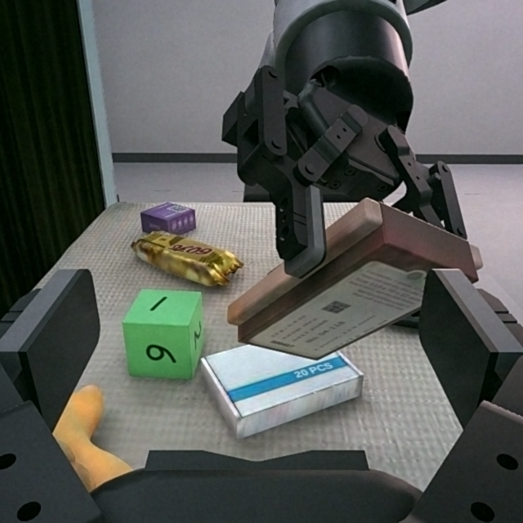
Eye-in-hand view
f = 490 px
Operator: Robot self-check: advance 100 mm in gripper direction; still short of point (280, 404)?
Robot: Yes.
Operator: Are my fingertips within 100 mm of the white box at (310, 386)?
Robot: No.
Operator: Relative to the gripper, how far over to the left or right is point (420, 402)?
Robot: That's 153 mm right.
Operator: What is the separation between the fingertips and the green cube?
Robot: Close to 369 mm.
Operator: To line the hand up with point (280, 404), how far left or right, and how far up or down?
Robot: Slide 18 mm right and 238 mm down.
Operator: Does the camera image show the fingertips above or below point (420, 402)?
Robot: In the camera image, the fingertips are above point (420, 402).
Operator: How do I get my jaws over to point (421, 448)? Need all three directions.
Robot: 137 mm right, 263 mm down and 193 mm forward, gripper frame.
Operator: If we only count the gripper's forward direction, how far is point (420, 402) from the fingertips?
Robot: About 250 mm, forward only.
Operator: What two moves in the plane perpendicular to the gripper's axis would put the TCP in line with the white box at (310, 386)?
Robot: The in-plane displacement from the gripper axis to the white box at (310, 386) amounts to 45 mm right and 237 mm down.
